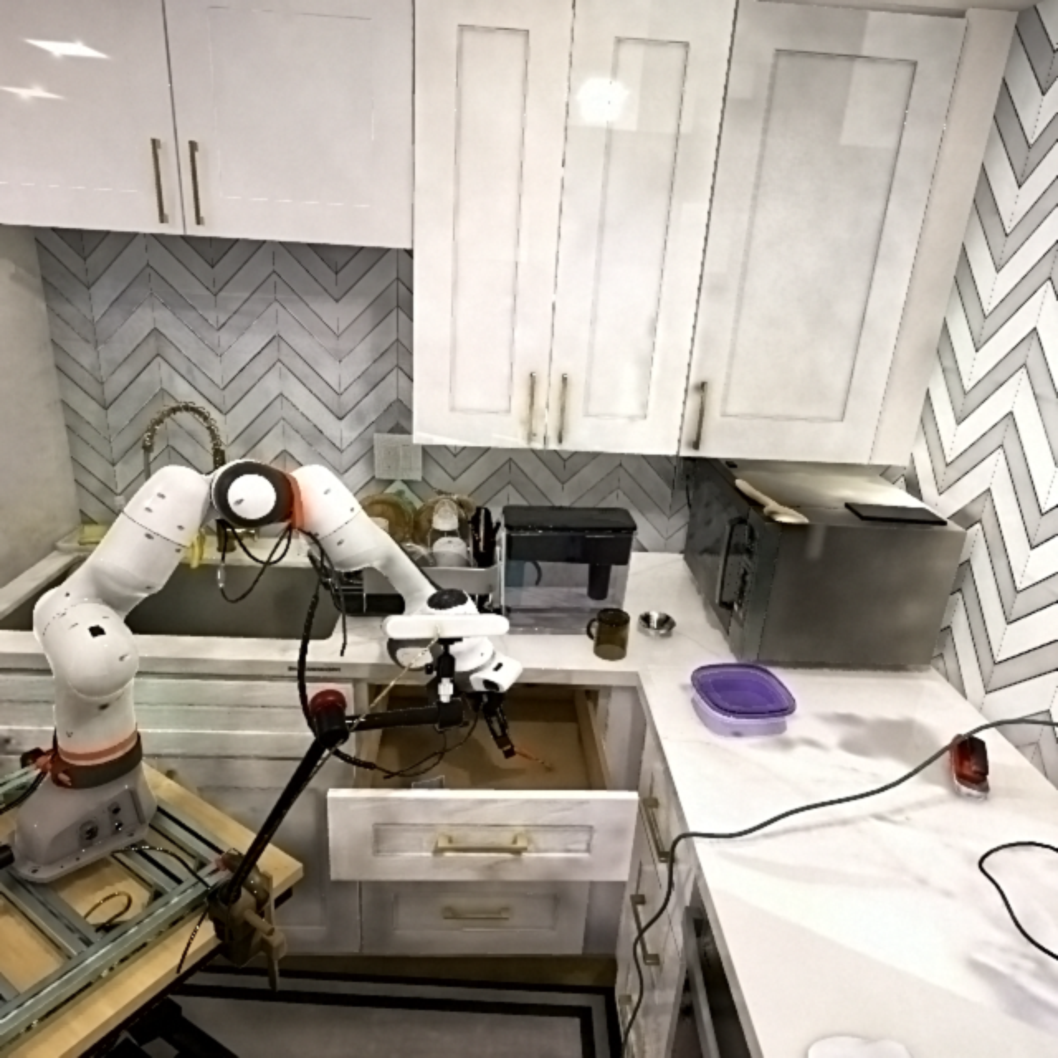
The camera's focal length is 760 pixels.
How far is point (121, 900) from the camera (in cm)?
118.2
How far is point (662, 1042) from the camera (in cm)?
130.4
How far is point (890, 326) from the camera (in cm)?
164.5
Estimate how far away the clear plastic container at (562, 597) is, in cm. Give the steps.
Real size ≈ 27.5 cm
Edge pixels: (501, 572), (626, 589)
Size in the image = sqrt((626 - 501)^2 + (589 - 572)^2) = 126 px
Distance from the camera = focal length * real size / size in the image = 760 * 27.5 / 126 = 165.9 cm
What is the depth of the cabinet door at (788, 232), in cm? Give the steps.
Real size ≈ 44.7 cm
Edge pixels: (707, 222), (915, 249)
Size in the image = sqrt((915 - 707)^2 + (249 - 222)^2) = 210 px
Distance from the camera = focal length * real size / size in the image = 760 * 44.7 / 210 = 161.8 cm
